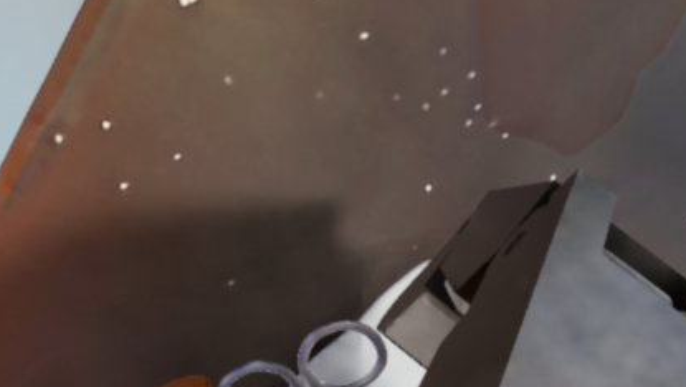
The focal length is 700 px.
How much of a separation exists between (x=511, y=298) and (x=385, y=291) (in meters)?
0.144

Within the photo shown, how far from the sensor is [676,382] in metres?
0.080

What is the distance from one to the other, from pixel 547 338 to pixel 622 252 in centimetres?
4.3

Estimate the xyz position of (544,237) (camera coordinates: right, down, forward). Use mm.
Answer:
(26, 6, 92)

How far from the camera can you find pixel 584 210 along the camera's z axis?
0.315 ft

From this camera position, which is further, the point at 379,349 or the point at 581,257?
the point at 379,349

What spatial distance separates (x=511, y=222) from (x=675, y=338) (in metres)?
0.037

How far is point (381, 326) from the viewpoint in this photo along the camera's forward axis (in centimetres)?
18.4

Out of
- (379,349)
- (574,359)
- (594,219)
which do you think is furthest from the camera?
(379,349)

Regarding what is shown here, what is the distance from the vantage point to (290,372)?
19.1cm

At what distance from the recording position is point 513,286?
0.088m

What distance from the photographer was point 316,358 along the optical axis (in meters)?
0.235

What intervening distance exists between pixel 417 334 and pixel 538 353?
0.105 m

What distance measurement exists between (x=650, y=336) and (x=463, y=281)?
1.51 inches

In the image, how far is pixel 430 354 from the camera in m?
0.177

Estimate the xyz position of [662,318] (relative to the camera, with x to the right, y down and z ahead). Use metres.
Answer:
(0.038, 0.015, 0.088)

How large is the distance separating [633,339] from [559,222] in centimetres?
1.7

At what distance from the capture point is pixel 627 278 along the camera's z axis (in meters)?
0.090

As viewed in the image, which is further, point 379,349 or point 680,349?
point 379,349

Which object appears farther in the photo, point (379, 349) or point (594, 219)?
point (379, 349)

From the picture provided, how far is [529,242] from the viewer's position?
9.7 cm

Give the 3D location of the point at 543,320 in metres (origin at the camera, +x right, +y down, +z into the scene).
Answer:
(0.021, 0.014, 0.076)

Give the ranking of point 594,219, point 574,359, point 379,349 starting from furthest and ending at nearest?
point 379,349, point 594,219, point 574,359
